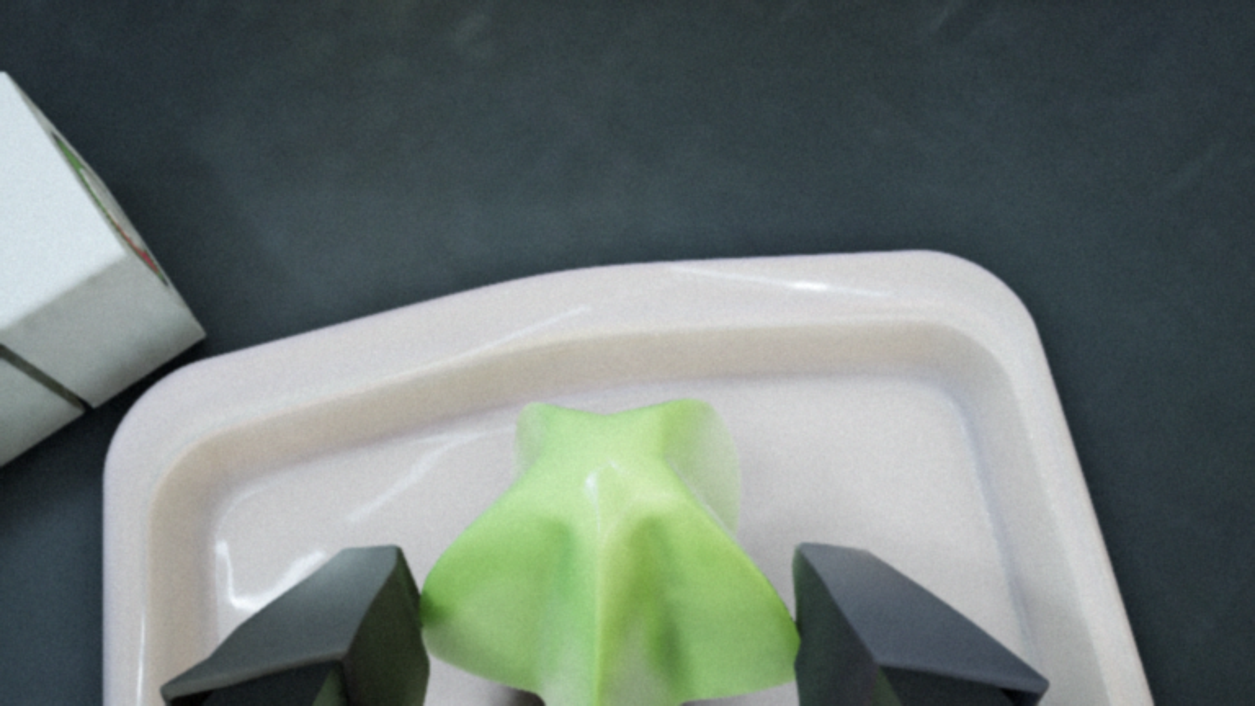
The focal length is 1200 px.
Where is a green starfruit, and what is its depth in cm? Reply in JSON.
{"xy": [607, 512], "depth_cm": 12.1}
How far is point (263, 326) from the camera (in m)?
0.205
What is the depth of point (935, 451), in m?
0.196
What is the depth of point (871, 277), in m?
0.195
